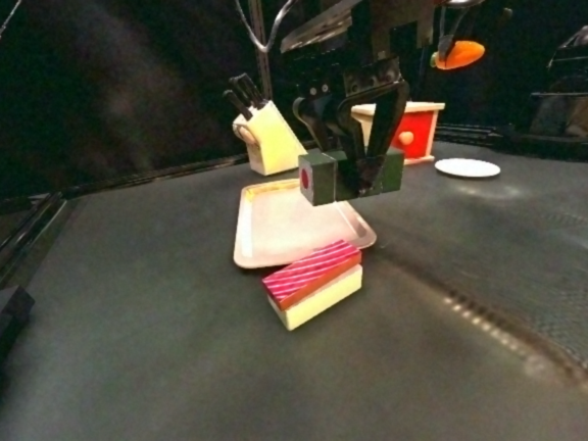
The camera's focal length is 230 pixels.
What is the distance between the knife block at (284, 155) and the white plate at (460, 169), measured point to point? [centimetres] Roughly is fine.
33
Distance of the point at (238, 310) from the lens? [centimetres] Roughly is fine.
18
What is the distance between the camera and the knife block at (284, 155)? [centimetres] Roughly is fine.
46
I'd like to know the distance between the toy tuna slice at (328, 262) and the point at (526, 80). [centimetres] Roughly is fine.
85
